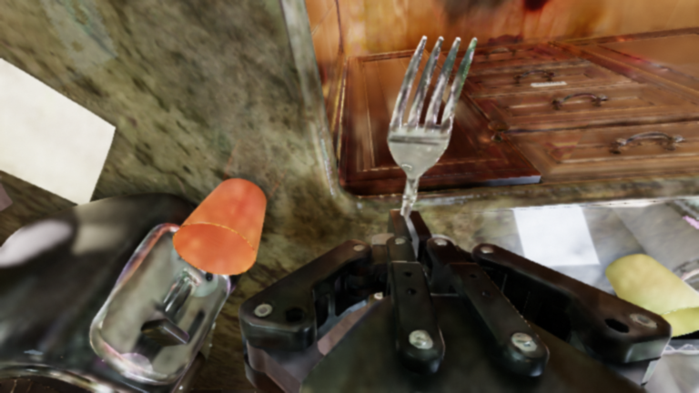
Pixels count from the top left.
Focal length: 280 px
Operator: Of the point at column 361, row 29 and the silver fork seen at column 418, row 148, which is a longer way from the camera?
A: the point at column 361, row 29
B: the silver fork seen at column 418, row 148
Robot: A
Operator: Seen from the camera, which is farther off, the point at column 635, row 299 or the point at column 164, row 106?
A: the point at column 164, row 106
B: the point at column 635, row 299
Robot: B
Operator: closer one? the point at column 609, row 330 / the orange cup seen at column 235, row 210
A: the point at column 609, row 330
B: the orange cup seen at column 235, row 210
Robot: A
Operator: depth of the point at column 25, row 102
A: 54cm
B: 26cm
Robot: B
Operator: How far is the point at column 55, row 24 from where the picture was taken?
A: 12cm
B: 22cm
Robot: B
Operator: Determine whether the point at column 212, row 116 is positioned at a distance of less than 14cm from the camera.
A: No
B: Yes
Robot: A
